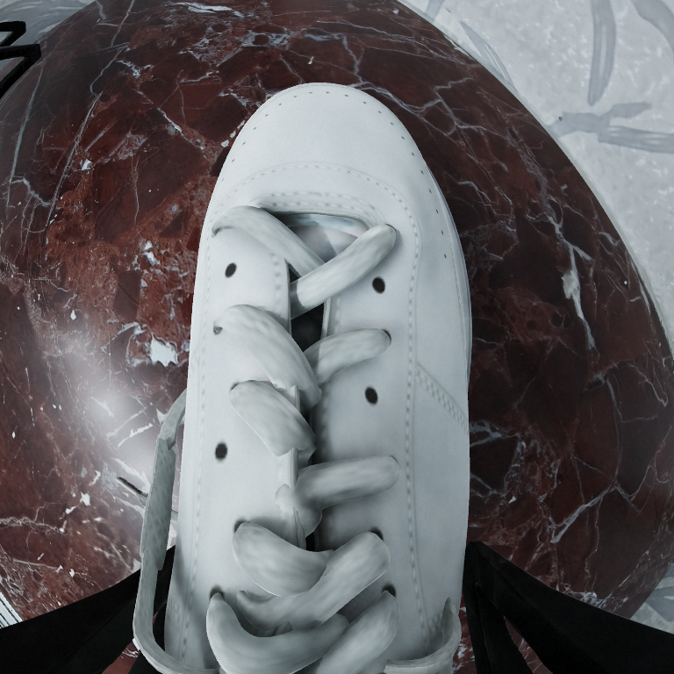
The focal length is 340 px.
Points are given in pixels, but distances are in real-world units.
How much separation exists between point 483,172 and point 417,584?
0.844 feet

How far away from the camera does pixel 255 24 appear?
0.22 meters

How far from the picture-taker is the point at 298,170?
0.08 metres

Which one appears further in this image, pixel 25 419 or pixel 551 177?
pixel 551 177

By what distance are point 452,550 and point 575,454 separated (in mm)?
213

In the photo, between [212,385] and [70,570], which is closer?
[212,385]

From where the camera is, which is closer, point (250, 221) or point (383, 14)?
point (250, 221)

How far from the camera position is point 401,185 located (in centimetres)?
8.7

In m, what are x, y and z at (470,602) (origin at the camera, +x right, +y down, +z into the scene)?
(0.039, 0.077, 0.071)

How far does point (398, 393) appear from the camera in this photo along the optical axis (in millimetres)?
70

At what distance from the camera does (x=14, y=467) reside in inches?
6.37

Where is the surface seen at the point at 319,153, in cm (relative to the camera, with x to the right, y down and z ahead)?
(-0.5, -5.1, 8.4)

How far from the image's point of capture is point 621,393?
212 millimetres

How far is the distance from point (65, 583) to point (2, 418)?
0.14 meters

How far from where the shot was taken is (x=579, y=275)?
0.710ft

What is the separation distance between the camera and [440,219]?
0.325 feet

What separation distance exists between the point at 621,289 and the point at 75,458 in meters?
0.45

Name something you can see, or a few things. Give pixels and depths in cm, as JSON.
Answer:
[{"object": "white shoe", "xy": [276, 556], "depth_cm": 3.4}, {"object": "white shoelace", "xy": [163, 491], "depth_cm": 6.6}]
